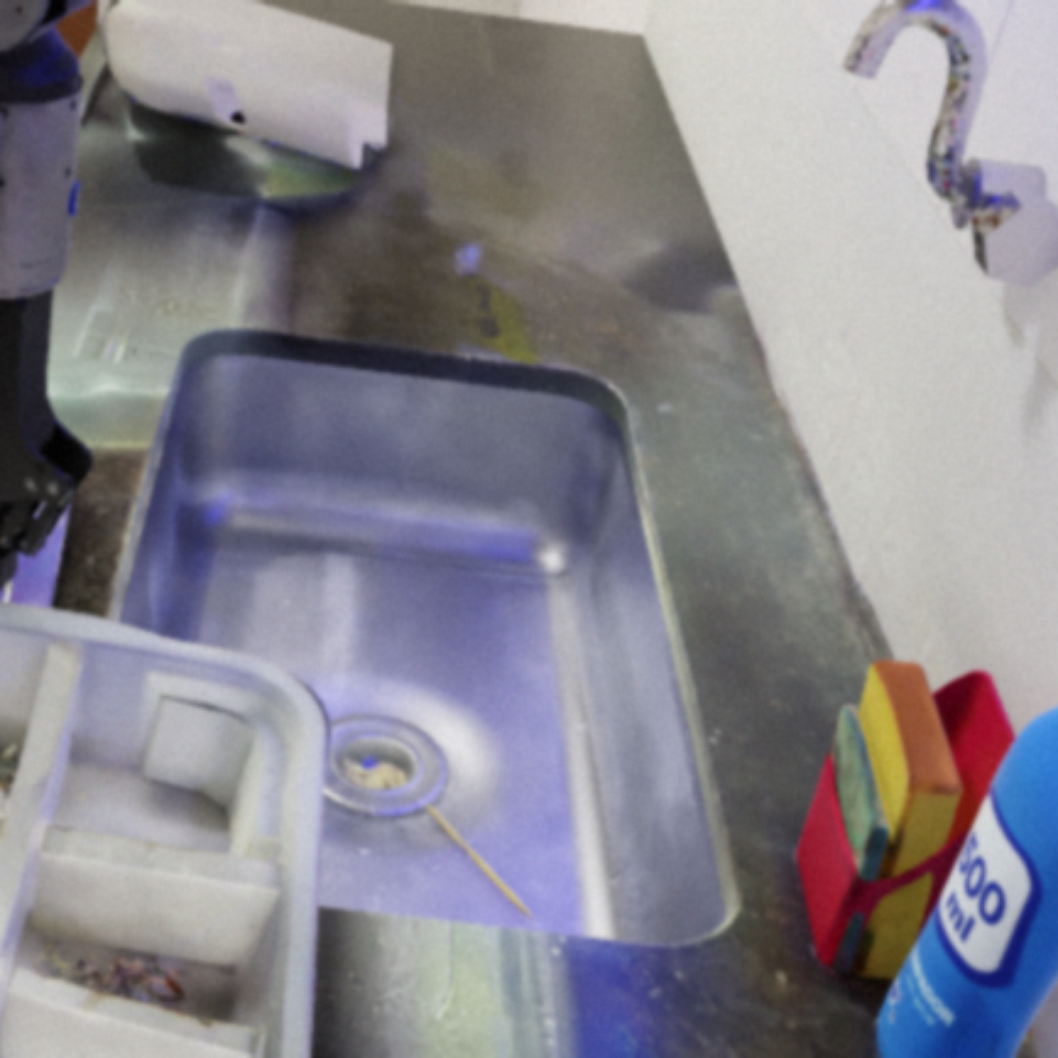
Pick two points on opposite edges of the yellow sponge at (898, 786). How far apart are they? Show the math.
True size: about 8.5 cm
Edges: (869, 670), (917, 863)
Apparent size = sqrt((917 - 869)^2 + (863 - 670)^2) = 199 px
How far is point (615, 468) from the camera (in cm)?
111.0
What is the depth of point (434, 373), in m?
1.13
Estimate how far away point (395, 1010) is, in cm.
64.1
